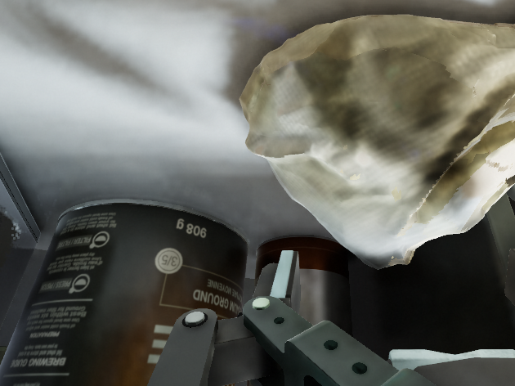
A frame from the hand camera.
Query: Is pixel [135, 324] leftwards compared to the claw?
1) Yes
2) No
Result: 1
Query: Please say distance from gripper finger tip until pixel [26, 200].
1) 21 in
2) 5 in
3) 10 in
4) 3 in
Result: 3
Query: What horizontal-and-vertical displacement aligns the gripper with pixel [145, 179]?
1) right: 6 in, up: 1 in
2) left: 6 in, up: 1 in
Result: 2
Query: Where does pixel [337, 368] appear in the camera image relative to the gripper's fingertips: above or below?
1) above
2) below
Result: 2
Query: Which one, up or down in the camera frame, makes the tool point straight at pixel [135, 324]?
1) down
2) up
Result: 1
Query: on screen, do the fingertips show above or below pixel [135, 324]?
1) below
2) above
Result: 2
